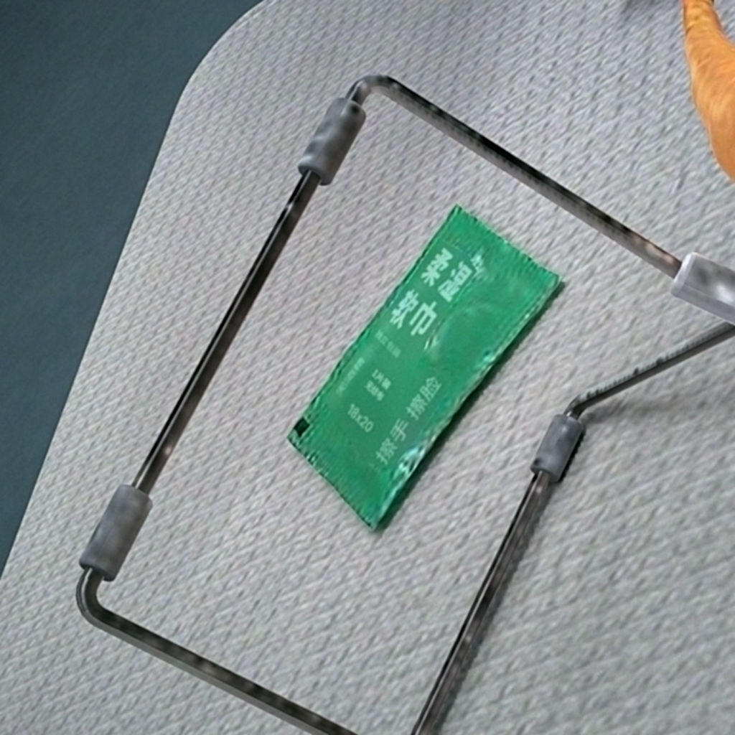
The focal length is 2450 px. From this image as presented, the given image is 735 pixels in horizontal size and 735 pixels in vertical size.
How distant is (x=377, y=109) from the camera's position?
939 millimetres

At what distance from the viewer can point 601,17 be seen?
2.742 feet

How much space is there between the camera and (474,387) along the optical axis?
2.469 ft

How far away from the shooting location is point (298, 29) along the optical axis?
1.053 meters

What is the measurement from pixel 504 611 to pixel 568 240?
0.142 m

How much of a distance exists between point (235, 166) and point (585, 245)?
29.4 cm

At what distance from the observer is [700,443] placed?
2.133 ft

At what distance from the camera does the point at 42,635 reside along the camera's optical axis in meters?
0.904

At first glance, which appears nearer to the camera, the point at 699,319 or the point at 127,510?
the point at 127,510

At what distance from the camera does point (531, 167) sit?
1.891 feet

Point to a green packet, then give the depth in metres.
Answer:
(452, 334), 0.776 metres

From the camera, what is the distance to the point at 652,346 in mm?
695

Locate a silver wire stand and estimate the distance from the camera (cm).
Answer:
(118, 533), 52.6 cm

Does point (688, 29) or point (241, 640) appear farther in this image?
point (241, 640)

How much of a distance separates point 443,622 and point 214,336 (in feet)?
0.589

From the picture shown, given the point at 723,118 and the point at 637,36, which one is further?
the point at 637,36

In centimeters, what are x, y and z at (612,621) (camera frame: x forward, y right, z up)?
(63.5, 6.3, -6.6)

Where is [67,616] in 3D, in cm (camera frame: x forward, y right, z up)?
(89.7, -11.0, -9.1)

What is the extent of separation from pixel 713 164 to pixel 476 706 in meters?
0.180
